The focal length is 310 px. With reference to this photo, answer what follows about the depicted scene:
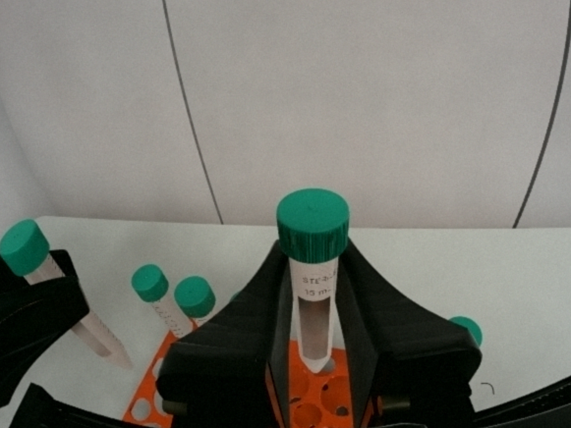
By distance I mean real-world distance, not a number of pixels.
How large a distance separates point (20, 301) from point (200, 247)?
0.922 feet

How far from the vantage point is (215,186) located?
1.309 feet

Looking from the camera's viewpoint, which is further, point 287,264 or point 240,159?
point 240,159

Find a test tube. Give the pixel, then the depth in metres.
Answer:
[317, 277], 0.099 metres

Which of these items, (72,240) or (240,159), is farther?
(72,240)

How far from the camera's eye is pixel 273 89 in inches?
11.67

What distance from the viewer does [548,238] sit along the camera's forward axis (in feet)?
0.95

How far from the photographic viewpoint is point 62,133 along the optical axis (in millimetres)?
400

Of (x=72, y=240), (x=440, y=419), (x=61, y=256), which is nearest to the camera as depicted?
(x=440, y=419)

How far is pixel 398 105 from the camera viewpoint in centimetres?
27.7

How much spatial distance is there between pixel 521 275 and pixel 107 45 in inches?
21.60

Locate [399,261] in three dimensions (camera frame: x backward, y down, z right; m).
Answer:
(-0.312, 0.052, 0.122)

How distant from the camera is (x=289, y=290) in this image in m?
0.10

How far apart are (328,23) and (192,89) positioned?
165 mm

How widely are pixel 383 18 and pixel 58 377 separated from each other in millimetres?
484

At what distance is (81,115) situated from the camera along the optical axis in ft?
1.21

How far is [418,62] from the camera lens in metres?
0.24

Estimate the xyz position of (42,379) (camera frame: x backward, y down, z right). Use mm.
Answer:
(-233, 183, -273)
